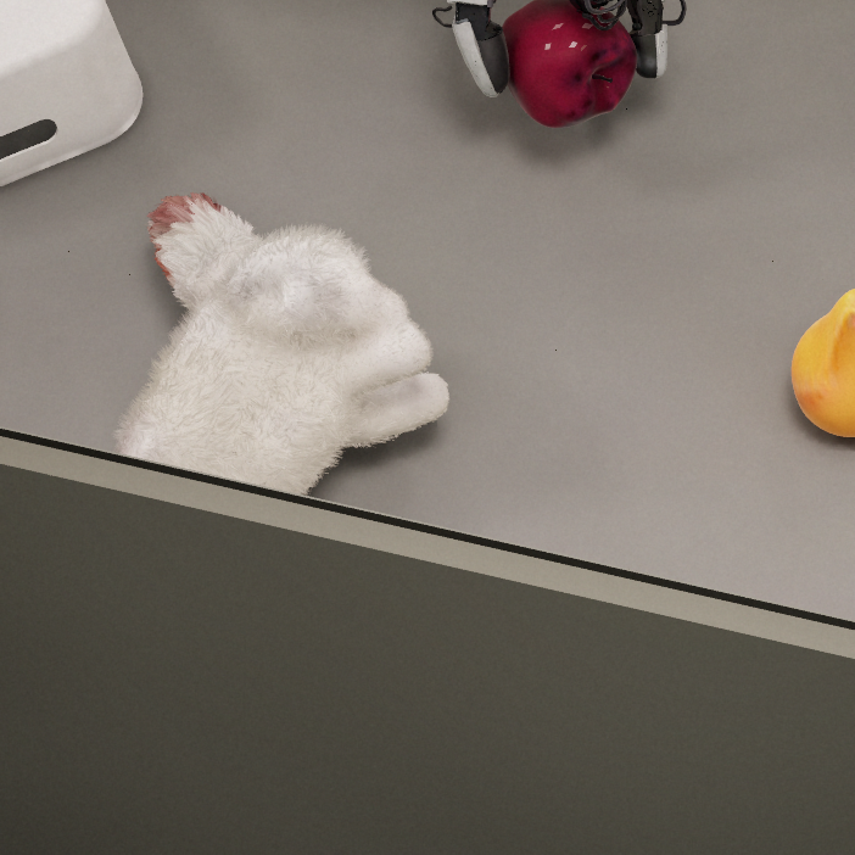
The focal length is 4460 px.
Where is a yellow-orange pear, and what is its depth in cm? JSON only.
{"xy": [838, 356], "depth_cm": 253.4}
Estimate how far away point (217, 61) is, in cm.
276.0
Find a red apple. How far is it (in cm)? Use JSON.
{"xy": [554, 88], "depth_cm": 262.6}
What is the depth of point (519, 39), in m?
2.641
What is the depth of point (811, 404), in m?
2.551
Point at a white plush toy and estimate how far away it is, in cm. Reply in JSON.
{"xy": [277, 314], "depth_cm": 248.1}
